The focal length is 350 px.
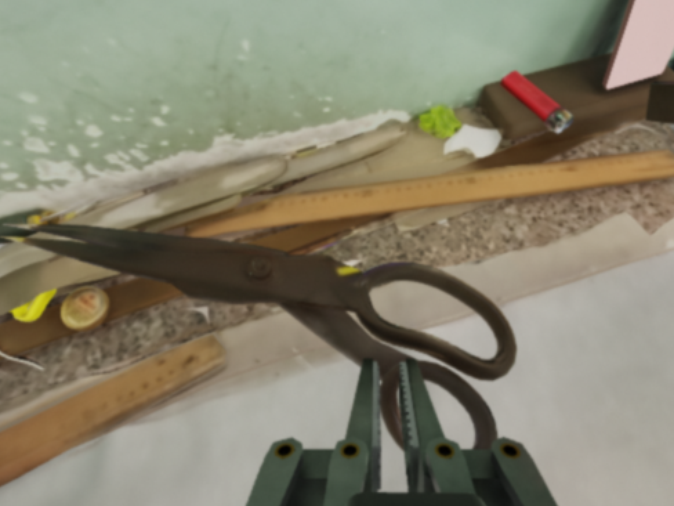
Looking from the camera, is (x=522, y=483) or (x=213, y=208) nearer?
(x=522, y=483)

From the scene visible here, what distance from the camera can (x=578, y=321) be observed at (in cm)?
26.6

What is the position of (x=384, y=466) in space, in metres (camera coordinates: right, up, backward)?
(0.035, -0.152, -0.242)

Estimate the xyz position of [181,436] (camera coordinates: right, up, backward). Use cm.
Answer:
(-11.2, -13.4, -26.8)

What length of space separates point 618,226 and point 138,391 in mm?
437

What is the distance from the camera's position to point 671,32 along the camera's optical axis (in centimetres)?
30.2

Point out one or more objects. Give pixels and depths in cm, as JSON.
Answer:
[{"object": "brown ruler", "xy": [511, 155], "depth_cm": 34.3}, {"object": "dark brown tailor scissors", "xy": [212, 274], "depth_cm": 19.9}, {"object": "phone", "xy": [649, 24], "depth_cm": 29.2}, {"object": "long wooden ruler", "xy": [456, 187], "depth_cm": 32.6}]

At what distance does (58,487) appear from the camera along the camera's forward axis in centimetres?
26.4

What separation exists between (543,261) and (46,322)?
430mm

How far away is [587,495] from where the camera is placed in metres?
0.219

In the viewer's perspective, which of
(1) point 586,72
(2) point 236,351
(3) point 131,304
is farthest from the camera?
(1) point 586,72

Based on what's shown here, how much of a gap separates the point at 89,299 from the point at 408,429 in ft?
0.996

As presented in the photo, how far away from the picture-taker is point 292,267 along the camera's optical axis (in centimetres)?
19.8

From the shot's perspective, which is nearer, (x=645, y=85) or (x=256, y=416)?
(x=256, y=416)

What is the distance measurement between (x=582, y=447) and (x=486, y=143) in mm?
281

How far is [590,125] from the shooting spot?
34.9 centimetres

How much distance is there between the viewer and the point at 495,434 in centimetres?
15.1

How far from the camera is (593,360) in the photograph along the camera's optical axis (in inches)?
9.96
